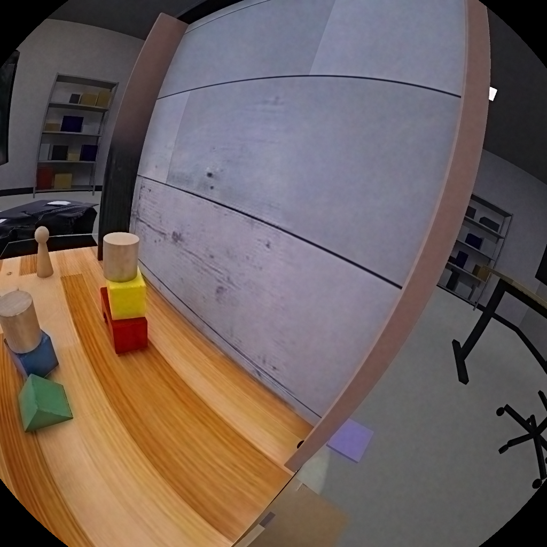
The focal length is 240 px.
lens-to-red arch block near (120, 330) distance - 14.7 centimeters
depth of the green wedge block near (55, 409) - 8.0 centimeters
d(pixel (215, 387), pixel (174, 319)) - 9.0 centimeters
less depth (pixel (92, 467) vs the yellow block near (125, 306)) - pixel (92, 467)
